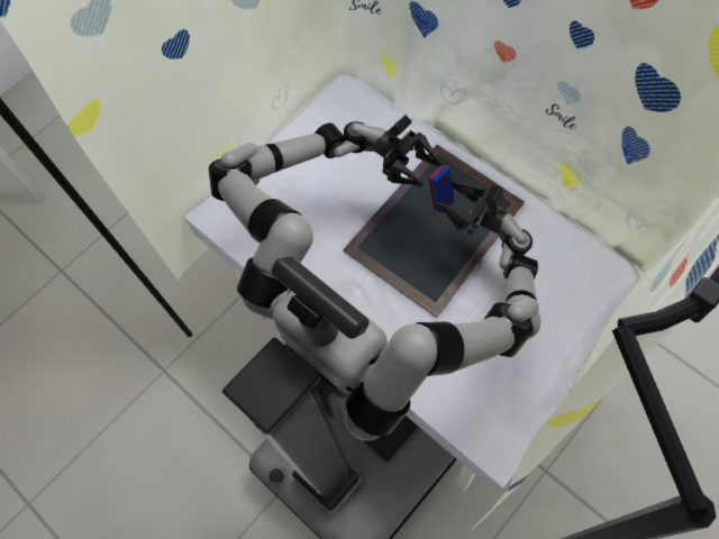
[request] Depth to pixel (437,391), please. Measure in metres.
[reply] 1.62 m or so.
[request] Depth to pixel (451,463), please. Measure in metres.
[reply] 2.17 m or so.
[request] Depth to pixel (361,536), please. Measure in metres.
[reply] 2.01 m or so.
[request] Depth to pixel (128,440), please. Measure in metres.
[reply] 2.37 m or so.
